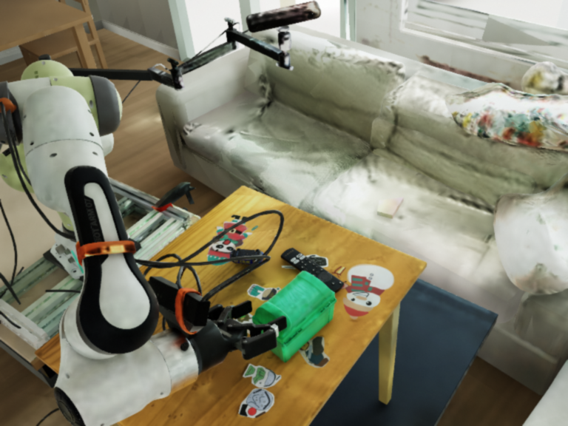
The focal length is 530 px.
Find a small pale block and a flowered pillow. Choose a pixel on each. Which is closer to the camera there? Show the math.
Small pale block: at (386, 211), depth: about 200.2 cm
Flowered pillow: at (544, 130), depth: about 175.7 cm
Compare the depths: 175.7 < 200.2
Closer: flowered pillow
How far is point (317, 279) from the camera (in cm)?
94.1
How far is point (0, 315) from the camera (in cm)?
130.2
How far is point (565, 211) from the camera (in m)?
1.595
